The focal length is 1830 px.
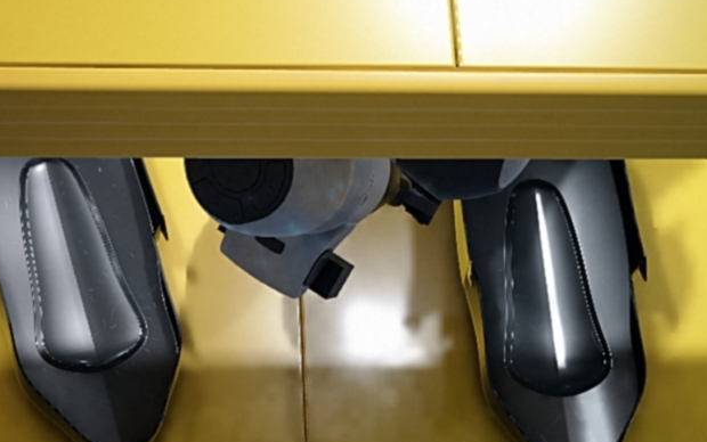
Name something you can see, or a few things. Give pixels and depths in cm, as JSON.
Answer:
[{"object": "black plastic housing", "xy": [61, 253], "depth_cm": 145.0}]

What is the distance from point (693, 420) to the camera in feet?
4.75

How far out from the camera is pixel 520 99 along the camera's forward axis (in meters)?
0.72

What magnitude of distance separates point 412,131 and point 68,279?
0.75 metres

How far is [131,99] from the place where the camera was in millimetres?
703

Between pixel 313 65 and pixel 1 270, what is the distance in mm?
769

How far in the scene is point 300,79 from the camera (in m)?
0.71

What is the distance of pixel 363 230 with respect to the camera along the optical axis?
1493 millimetres

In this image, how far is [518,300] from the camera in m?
1.47

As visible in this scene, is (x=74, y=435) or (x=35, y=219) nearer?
(x=74, y=435)

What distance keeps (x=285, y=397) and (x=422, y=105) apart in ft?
2.38

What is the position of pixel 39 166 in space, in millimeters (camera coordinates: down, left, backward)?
(-44, 253, -1479)

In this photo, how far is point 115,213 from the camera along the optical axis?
57.90 inches

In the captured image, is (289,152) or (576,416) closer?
(289,152)

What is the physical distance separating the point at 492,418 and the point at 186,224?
0.29m

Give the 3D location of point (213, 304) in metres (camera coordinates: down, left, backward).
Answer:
(0.066, 0.110, -1.448)

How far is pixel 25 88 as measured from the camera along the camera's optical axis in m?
0.69
